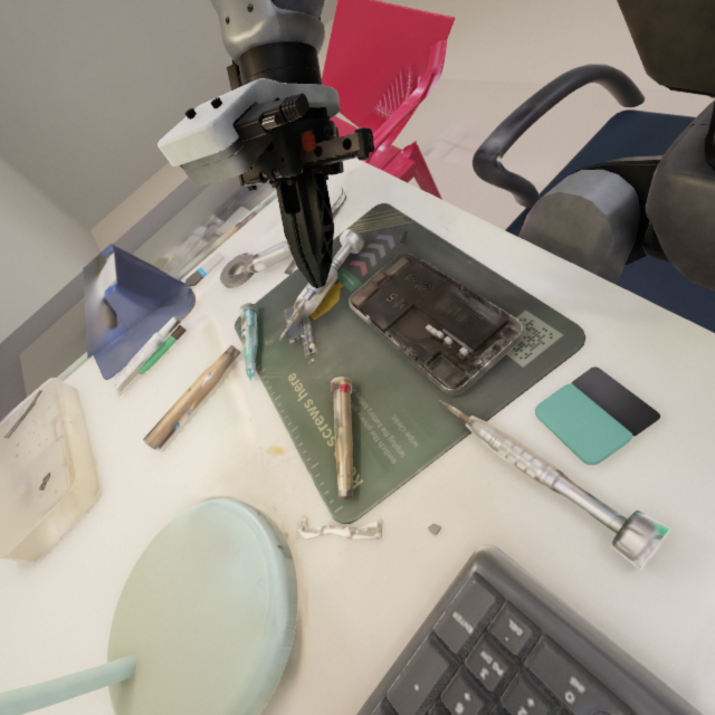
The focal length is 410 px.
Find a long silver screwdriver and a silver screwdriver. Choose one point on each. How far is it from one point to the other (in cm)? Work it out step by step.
Long silver screwdriver: pixel (640, 528), depth ~ 18.2 cm
Silver screwdriver: pixel (303, 302), depth ~ 37.0 cm
Offset in the image plane ~ 21.1 cm
Depth offset = 37.0 - 18.2 = 18.8 cm
Distance = sqrt(offset in the image plane**2 + depth offset**2) = sqrt(21.1**2 + 18.8**2) = 28.3 cm
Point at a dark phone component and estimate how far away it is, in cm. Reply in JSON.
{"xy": [426, 296], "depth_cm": 32.9}
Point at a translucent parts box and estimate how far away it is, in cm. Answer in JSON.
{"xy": [35, 513], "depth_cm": 36.2}
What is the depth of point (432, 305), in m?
0.321
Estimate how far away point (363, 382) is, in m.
0.318
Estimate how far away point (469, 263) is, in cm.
33.7
